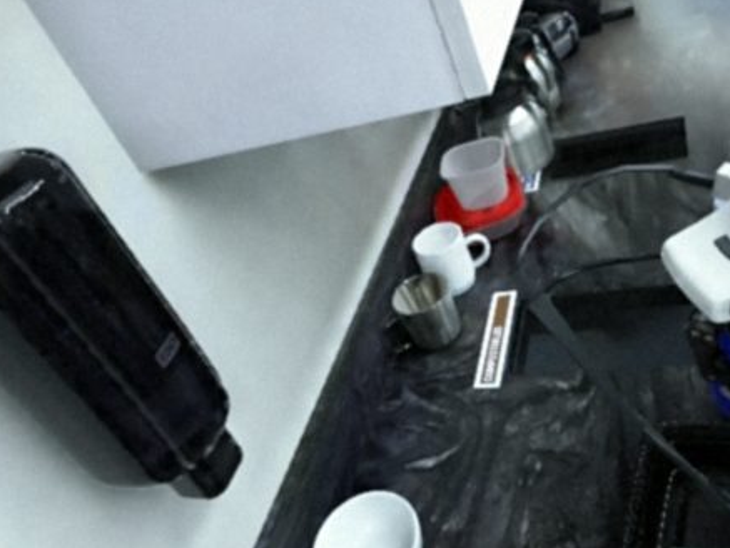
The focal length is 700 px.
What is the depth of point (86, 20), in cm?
53.5
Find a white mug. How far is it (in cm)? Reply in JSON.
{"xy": [428, 246], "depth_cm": 108.9}
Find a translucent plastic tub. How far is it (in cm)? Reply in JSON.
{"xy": [471, 164], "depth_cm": 118.4}
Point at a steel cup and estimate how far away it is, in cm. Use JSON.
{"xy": [420, 299], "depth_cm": 102.9}
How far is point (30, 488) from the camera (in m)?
0.49
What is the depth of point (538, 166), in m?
1.25
